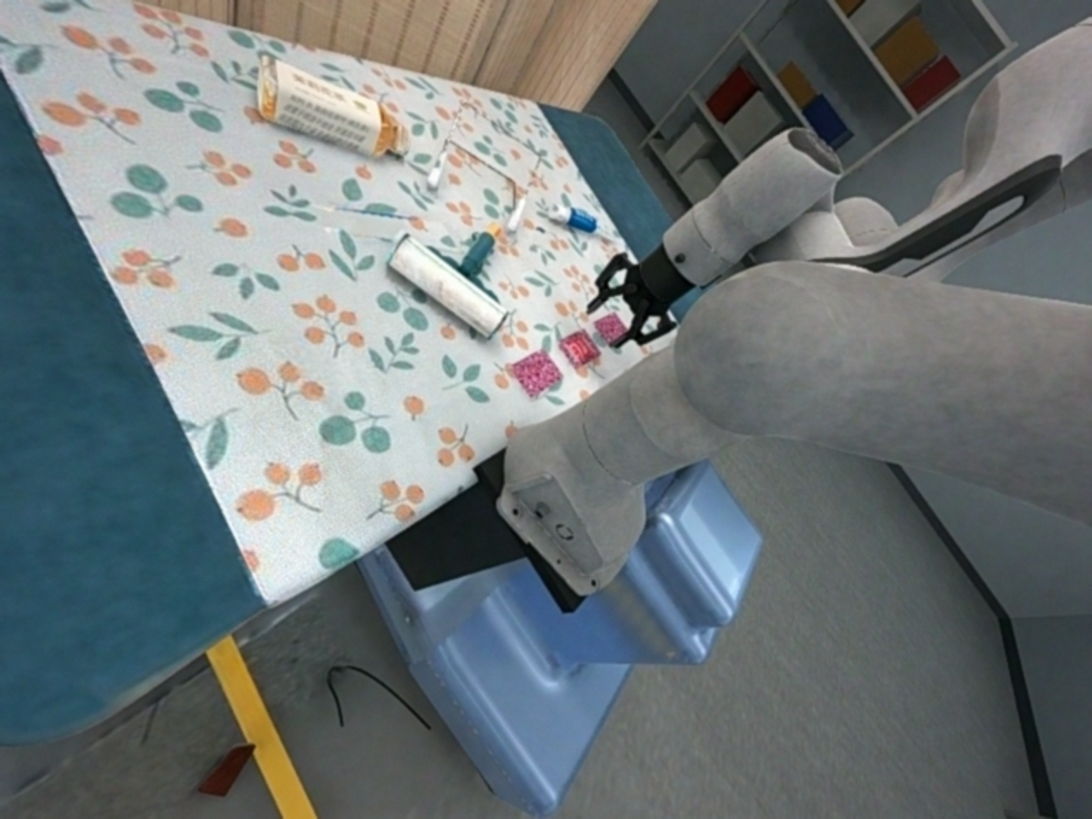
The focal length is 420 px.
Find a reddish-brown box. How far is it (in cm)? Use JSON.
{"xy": [218, 777], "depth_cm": 76.5}
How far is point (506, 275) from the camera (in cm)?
70.0
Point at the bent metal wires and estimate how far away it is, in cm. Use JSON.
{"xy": [516, 216], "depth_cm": 73.5}
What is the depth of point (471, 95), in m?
0.87
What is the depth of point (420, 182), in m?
0.67
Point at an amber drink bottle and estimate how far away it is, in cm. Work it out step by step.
Position in the image: (344, 124)
Opposite edges: (315, 134), (336, 85)
Apparent size = √((336 − 315)² + (134 − 85)²) = 53 px
Real size ≈ 7.1 cm
Distance = focal length × real size ÷ apparent size = 420 × 7.1 ÷ 53 = 56.3 cm
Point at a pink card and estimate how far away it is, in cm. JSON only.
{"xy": [541, 366], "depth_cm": 65.1}
